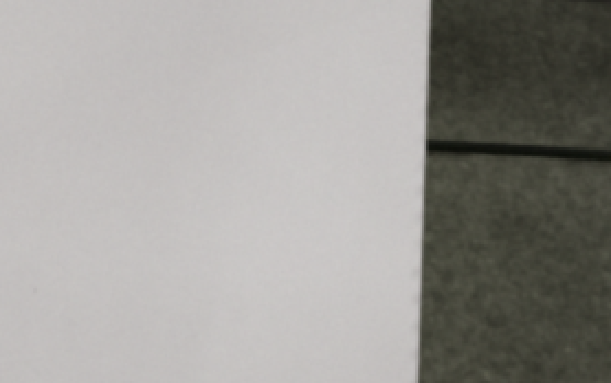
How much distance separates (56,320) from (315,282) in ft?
0.32

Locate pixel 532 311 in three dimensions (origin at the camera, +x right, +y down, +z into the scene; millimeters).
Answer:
(229, 121, 1177)

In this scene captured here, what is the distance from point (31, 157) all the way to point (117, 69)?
0.188 feet

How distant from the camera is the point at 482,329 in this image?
1162 millimetres

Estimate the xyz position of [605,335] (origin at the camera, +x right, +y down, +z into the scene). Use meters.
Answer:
(0.297, 0.143, 1.166)

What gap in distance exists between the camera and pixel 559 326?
1169 millimetres

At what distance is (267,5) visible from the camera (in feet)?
1.70

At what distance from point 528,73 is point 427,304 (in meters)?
0.34

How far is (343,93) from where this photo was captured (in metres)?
0.49

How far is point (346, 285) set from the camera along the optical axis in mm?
438

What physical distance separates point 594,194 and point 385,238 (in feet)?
2.82

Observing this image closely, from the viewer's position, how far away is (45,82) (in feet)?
1.60

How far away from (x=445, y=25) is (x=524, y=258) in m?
0.33

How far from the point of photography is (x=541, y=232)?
4.045 ft

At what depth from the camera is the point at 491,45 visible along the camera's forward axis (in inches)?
54.40

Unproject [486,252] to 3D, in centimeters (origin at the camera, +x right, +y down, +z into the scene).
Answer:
(18.8, 6.3, 121.5)

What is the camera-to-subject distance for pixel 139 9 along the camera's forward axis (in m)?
0.51
